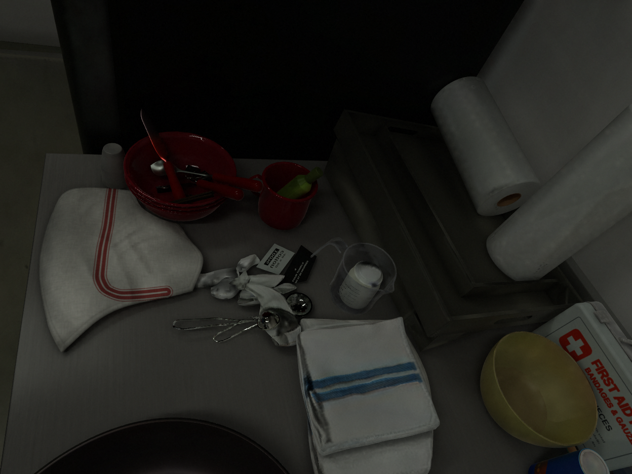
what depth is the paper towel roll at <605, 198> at 53.5 cm.
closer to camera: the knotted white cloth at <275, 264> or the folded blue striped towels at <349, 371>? The folded blue striped towels.
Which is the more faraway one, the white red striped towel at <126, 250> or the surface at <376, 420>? The white red striped towel at <126, 250>.
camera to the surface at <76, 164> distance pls 66.2 cm.
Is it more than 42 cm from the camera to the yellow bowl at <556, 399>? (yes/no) Yes.
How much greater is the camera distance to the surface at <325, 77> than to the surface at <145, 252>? 13.7 cm.
